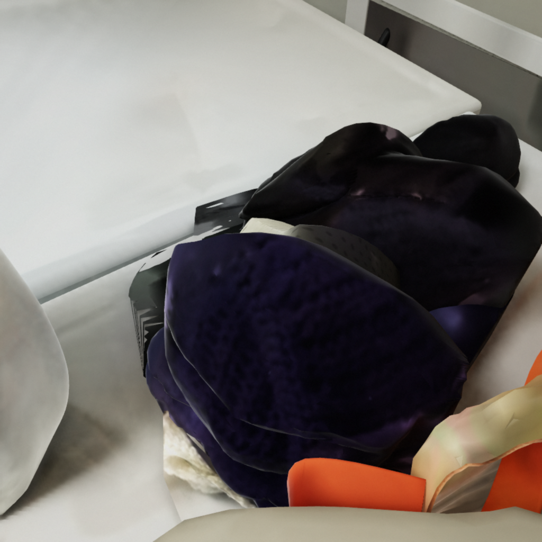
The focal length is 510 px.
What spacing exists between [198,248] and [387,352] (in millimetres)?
105

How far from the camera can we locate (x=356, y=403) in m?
0.22

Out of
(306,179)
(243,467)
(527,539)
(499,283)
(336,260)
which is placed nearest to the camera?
(527,539)

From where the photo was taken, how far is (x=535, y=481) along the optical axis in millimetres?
217

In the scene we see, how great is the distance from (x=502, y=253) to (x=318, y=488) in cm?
18.5

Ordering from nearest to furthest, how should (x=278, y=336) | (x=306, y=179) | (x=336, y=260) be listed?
(x=278, y=336)
(x=336, y=260)
(x=306, y=179)

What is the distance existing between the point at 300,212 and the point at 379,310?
0.17 metres

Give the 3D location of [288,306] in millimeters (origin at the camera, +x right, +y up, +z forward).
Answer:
(8, -16, 224)

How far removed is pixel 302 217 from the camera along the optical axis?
0.39 m

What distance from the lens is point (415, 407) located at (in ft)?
0.76

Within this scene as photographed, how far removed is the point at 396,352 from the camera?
22.8cm

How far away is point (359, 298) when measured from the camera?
0.23 m

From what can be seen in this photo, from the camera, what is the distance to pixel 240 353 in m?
0.23

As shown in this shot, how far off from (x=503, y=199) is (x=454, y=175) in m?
0.03

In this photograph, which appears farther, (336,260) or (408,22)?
(408,22)

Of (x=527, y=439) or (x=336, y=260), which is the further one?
(x=336, y=260)

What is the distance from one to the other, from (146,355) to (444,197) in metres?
0.24

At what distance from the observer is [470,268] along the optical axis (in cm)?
30.6

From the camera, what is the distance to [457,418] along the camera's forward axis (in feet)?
0.61

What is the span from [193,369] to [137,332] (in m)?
0.14

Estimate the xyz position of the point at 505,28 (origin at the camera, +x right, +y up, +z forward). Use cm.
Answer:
(31.9, 32.9, 69.3)

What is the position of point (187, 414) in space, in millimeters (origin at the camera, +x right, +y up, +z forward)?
(-48, -83, 294)

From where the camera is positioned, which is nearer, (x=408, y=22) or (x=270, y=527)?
(x=270, y=527)
